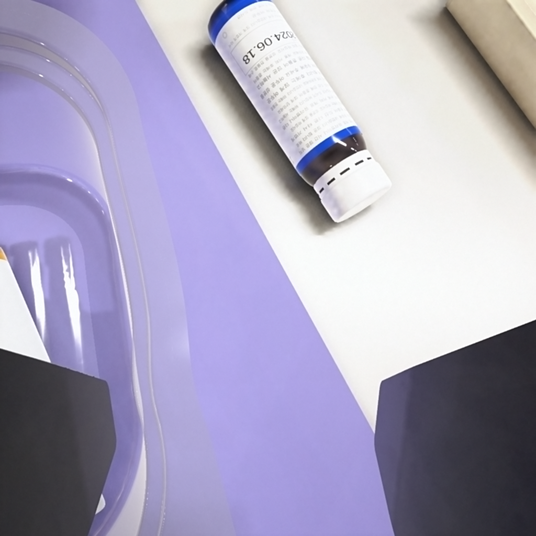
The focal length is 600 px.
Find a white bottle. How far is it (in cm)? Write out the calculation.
Location: (270, 74)
Opposite edges: (252, 103), (314, 63)
Apparent size = √((314 − 252)² + (103 − 63)²) = 74 px
Physical size ≈ 2.3 cm
Distance from the camera = focal length × physical size / apparent size = 600 × 2.3 / 74 = 18.6 cm
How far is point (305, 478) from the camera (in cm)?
17.8
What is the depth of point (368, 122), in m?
0.212
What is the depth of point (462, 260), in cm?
20.5
